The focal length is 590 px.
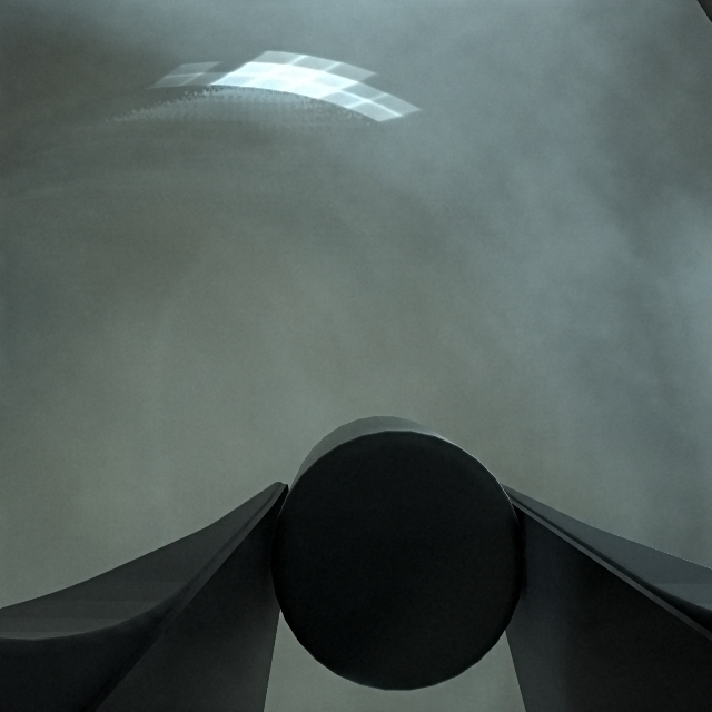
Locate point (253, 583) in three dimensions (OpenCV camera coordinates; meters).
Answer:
(-0.015, 0.033, 0.085)

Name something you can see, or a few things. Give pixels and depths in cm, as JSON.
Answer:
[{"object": "black cap", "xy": [382, 498], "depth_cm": 9.4}]

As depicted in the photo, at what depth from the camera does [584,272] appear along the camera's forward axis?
7.41 inches

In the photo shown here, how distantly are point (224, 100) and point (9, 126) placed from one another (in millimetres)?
86

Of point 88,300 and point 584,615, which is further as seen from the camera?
point 88,300

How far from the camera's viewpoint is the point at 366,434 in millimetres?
97

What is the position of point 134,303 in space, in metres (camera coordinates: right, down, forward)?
(-0.094, -0.022, 0.248)

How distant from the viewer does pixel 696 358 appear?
16.3 cm

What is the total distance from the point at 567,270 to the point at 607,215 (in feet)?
0.074

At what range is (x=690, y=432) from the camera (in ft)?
0.544

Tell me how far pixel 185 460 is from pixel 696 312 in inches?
7.66

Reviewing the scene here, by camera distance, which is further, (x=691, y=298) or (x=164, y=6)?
(x=164, y=6)

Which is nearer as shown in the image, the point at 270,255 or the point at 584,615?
the point at 584,615

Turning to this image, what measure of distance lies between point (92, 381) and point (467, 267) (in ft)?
0.531

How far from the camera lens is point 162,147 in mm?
236

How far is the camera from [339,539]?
93mm

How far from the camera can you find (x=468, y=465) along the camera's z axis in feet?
0.310

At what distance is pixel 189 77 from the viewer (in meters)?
0.219
